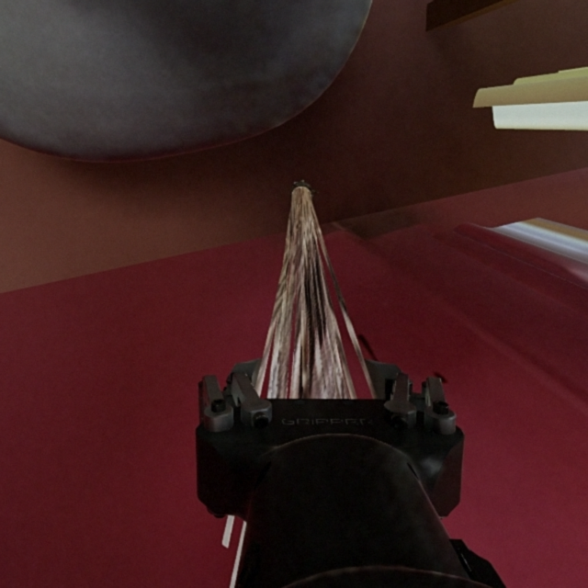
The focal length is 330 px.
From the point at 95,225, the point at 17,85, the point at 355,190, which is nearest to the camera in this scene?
the point at 17,85

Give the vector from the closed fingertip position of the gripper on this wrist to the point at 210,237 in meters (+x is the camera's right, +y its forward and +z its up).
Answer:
(-0.188, 0.463, 0.165)

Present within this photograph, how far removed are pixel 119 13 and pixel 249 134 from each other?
168 millimetres

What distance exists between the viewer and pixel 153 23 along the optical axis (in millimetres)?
320

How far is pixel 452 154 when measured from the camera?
0.732m

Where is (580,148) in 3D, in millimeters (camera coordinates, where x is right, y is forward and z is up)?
(694, 798, 353)

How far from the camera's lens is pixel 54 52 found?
0.316 meters

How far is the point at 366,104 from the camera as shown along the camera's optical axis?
64.4 cm

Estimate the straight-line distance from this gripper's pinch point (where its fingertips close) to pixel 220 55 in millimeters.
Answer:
330

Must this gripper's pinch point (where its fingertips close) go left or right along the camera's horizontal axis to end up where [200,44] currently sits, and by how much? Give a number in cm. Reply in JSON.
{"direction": "left", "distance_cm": 10.8}

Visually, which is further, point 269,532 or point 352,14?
point 352,14

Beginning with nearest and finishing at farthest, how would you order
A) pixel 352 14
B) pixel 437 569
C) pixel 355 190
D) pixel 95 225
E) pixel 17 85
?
pixel 437 569 → pixel 17 85 → pixel 352 14 → pixel 95 225 → pixel 355 190

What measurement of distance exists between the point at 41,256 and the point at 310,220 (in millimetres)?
575

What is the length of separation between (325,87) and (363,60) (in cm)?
26.6

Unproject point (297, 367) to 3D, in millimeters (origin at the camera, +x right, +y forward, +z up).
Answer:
(2, 191, -42)

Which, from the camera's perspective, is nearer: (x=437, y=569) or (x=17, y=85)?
(x=437, y=569)

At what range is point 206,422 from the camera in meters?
0.111

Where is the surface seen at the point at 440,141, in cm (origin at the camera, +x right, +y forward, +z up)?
(31.7, 71.1, 33.1)

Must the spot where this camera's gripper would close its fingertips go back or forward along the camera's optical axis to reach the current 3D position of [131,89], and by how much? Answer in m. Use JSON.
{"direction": "forward", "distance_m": 0.112}

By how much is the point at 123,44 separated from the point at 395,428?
0.412m

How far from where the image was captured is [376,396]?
184mm

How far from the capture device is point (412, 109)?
26.31 inches

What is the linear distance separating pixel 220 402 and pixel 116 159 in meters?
0.404

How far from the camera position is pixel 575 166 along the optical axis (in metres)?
0.819

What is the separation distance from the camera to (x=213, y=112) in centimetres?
37.6

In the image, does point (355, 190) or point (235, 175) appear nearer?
point (235, 175)

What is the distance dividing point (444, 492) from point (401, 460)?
33mm
